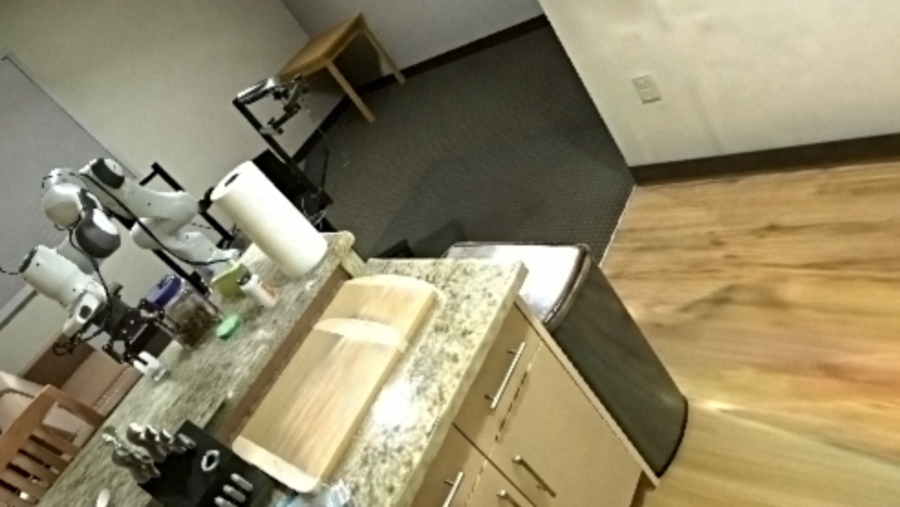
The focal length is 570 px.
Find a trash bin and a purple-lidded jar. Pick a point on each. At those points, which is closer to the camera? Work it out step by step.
Trash bin: pixel (571, 312), depth ≈ 127.3 cm
Purple-lidded jar: pixel (198, 317), depth ≈ 145.4 cm
Compare the depths: 127.3 < 145.4
Closer to the camera: trash bin
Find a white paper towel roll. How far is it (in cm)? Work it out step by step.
Pixel: (269, 207)
Opposite edges: (227, 175), (316, 265)
Span in pixels = sqrt((316 - 227)^2 + (265 - 175)^2) = 127 px
Real span ≈ 30.2 cm
Distance = focal length * real span / span in pixels = 570 * 30.2 / 127 = 135.5 cm
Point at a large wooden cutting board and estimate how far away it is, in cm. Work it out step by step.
Pixel: (386, 308)
Opposite edges: (270, 476), (398, 276)
Span in pixels = sqrt((398 - 270)^2 + (476 - 276)^2) = 237 px
Real span ≈ 48.9 cm
Distance = focal length * real span / span in pixels = 570 * 48.9 / 237 = 117.6 cm
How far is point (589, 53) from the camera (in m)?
2.065
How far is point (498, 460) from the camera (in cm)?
111.6
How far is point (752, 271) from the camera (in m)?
1.788
